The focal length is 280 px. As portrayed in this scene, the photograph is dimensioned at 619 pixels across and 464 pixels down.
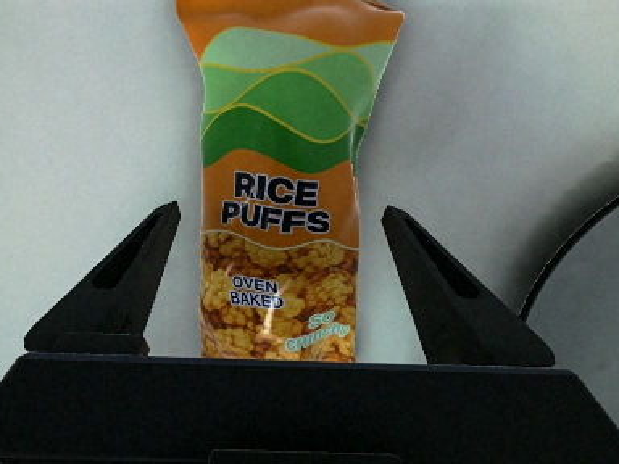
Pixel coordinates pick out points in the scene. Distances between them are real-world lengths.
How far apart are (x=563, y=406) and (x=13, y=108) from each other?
0.810 feet

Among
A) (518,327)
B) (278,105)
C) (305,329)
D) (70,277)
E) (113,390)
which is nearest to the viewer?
(113,390)

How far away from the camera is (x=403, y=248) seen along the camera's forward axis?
11.2 centimetres

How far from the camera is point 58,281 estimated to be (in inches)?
6.10

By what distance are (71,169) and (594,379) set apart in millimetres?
351

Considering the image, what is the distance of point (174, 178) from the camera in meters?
0.154

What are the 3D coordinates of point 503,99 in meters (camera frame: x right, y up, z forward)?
(0.105, 0.074, 0.172)

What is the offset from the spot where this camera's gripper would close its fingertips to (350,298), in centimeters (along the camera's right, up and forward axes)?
(3.2, -4.1, 1.8)

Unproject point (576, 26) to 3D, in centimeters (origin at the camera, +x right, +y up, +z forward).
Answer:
(13.8, 10.9, 17.0)

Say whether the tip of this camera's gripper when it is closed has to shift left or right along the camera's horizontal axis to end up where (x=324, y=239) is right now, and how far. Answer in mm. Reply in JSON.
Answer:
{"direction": "right", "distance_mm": 18}

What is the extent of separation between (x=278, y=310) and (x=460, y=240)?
0.122 m

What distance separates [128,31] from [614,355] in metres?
0.349

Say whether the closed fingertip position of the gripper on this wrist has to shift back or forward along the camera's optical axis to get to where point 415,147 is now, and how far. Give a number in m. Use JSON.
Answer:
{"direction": "forward", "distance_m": 0.044}

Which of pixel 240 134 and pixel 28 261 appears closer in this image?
pixel 240 134

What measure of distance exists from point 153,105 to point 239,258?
4.03 inches

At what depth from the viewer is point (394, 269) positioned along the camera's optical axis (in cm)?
18.2

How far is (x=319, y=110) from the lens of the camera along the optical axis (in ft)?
0.373

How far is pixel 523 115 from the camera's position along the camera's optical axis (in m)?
0.175

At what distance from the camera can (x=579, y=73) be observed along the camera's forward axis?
17.5cm

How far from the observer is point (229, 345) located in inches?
5.42

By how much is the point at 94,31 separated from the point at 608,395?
383 millimetres

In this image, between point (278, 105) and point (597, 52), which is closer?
point (278, 105)

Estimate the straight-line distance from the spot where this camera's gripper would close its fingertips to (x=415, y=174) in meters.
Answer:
0.090

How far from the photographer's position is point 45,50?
133 millimetres

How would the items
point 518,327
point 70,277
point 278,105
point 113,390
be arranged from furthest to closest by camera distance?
1. point 70,277
2. point 278,105
3. point 518,327
4. point 113,390

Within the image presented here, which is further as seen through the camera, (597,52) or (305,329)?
(597,52)

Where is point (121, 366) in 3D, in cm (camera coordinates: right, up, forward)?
(-3.4, -2.4, 4.6)
